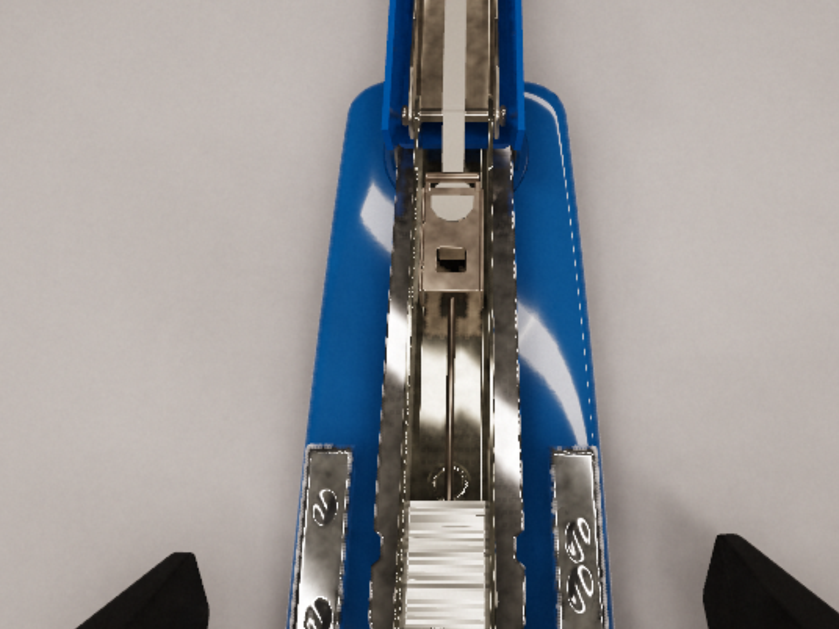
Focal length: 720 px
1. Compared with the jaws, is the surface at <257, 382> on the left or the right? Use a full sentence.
The lateral correction needed for the surface at <257, 382> is to the left.
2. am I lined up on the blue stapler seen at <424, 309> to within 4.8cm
yes
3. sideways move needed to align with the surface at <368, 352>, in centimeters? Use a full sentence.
Seen from the wrist camera, the surface at <368, 352> is offset from the fingertips by 1.7cm left.
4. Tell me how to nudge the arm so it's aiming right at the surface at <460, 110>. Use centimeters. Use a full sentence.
The horizontal and vertical correction to target the surface at <460, 110> is 0.1cm right and 5.4cm up.
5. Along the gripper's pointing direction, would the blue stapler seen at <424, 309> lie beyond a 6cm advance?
no
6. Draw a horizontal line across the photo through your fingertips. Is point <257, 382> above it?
Yes.
